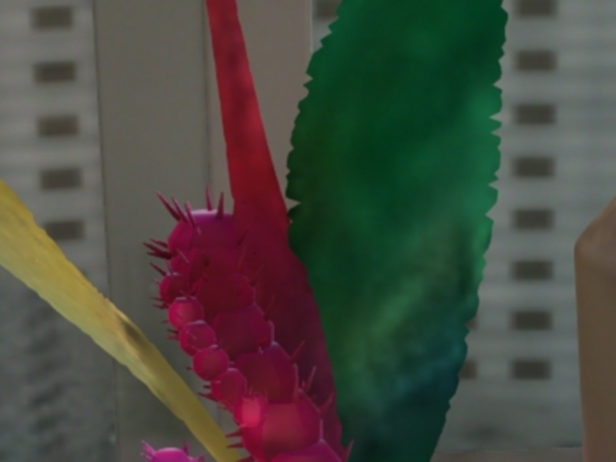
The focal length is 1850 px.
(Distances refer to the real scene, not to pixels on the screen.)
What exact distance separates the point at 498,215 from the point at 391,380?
0.214 metres

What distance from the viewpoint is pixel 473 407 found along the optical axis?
607mm

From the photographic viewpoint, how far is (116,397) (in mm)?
601

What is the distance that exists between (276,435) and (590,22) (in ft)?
0.820

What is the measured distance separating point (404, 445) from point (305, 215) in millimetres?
51

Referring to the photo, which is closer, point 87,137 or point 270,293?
point 270,293

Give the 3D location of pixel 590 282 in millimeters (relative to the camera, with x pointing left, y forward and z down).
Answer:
(-43, 284, 8)

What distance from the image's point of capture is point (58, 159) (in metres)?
0.579

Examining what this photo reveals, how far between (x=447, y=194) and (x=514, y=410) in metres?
0.241

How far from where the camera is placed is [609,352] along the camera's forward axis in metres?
0.283

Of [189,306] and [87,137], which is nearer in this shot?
[189,306]

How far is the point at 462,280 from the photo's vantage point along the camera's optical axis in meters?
0.380

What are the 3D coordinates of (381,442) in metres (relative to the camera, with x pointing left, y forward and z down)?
(-0.015, 0.380, 0.043)

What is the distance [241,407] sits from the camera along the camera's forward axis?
35.9 centimetres

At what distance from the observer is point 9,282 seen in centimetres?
58.7

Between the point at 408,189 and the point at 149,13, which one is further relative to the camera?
the point at 149,13

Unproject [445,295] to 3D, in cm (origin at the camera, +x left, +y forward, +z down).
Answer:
(-2.8, 38.0, 1.3)

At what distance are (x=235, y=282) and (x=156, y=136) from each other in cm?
21.6

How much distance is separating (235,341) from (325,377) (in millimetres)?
22

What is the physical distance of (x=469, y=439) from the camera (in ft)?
2.003

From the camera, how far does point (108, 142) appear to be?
576mm
